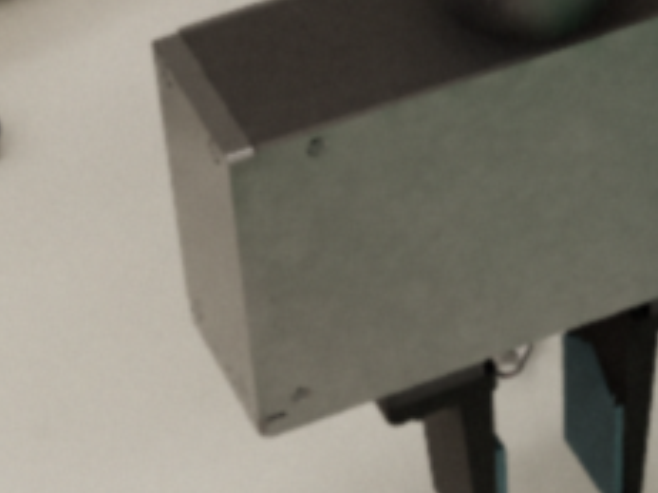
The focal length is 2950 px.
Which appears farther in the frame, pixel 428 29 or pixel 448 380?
pixel 448 380

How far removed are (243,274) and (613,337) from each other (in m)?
0.12

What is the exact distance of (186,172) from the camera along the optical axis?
0.63 metres

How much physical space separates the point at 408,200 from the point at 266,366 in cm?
4.8

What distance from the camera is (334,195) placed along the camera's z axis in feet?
1.98

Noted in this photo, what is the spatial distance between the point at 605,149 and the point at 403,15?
0.174ft

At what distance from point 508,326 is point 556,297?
0.01 m

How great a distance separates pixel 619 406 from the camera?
2.295 feet

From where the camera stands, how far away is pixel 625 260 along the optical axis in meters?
0.65

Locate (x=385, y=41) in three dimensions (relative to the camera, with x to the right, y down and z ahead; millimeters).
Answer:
(12, -42, 610)

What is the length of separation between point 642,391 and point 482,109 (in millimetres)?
118

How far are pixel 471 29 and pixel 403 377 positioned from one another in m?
0.08

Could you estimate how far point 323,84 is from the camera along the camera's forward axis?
0.60 metres

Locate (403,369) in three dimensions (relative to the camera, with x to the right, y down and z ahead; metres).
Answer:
(0.016, 0.027, 0.647)

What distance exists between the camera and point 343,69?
0.60m

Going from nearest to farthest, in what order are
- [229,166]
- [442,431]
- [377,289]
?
[229,166] → [377,289] → [442,431]

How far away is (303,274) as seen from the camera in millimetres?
615

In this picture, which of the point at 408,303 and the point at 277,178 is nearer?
the point at 277,178

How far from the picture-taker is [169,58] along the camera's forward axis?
0.61 m

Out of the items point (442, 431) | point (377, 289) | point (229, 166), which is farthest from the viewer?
point (442, 431)

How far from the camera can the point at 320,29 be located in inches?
24.18

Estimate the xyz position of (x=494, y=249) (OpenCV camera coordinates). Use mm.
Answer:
(36, 1, 634)
